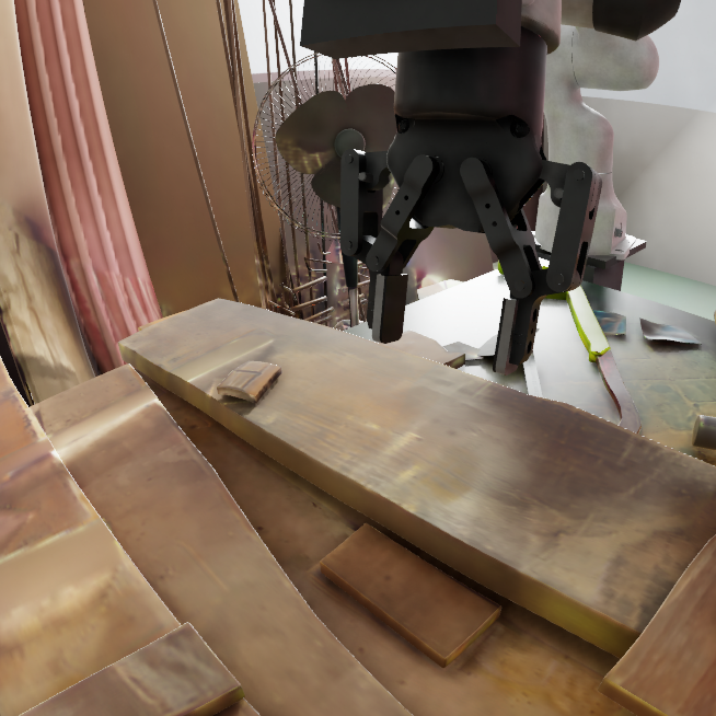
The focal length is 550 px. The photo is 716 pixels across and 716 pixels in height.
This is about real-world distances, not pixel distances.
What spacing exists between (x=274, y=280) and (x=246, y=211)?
0.28 meters

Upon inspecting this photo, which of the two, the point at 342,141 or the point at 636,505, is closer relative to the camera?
the point at 636,505

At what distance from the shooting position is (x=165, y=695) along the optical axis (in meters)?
0.17

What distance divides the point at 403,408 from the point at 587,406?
0.673 ft

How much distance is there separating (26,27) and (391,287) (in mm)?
1617

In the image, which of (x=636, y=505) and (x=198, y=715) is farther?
(x=636, y=505)

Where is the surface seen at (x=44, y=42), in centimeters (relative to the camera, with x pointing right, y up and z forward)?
(-90.5, 95.0, 124.8)

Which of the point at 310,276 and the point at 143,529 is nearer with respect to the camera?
the point at 143,529

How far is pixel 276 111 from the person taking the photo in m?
1.92

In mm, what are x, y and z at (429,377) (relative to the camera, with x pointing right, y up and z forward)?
(52, -14, 396)

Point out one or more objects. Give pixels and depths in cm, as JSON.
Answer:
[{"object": "wide wooden plank", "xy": [471, 450], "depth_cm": 31.5}, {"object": "long wooden plank", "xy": [24, 534], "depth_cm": 27.4}]

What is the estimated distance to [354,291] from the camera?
135.0 cm

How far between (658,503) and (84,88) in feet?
5.61

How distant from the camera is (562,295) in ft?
2.26

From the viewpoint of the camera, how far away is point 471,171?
240 millimetres

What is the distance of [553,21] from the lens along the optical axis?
0.702 feet

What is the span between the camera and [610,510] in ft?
0.83

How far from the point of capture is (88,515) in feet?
0.95
